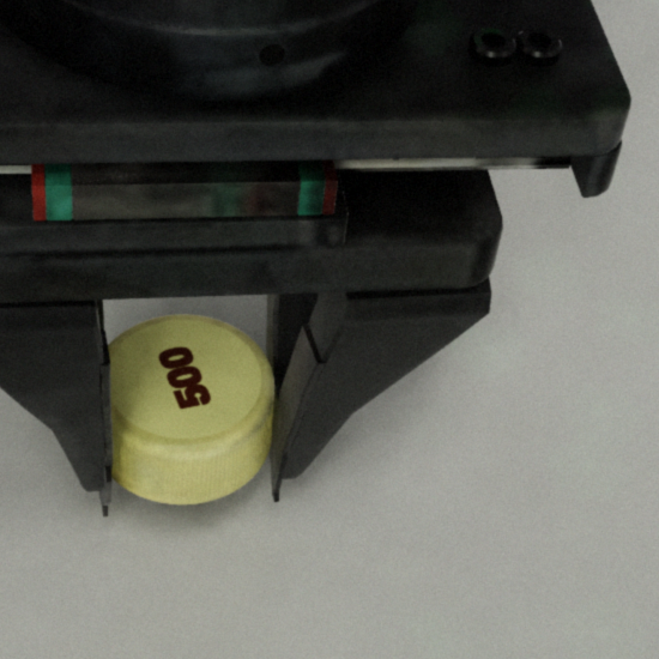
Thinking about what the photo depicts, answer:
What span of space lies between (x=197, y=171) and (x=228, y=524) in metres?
0.10

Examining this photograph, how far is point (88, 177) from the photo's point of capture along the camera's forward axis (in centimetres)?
19.0

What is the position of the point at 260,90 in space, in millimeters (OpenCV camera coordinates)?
(-8, -28, 189)

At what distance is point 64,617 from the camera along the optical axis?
267mm

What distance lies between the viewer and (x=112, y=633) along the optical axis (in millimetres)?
266

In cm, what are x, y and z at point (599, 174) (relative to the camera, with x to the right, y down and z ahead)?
(3.4, -2.0, 20.1)

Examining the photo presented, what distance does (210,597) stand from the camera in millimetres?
272

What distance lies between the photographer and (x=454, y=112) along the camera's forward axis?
0.629ft

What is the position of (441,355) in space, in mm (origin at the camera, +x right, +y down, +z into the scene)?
(22, 5, 315)

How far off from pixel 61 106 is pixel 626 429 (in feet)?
0.51

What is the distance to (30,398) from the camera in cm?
22.6

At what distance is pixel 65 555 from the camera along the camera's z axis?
0.28 metres

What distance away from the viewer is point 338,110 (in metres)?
0.19

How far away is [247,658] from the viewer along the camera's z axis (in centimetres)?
26.4
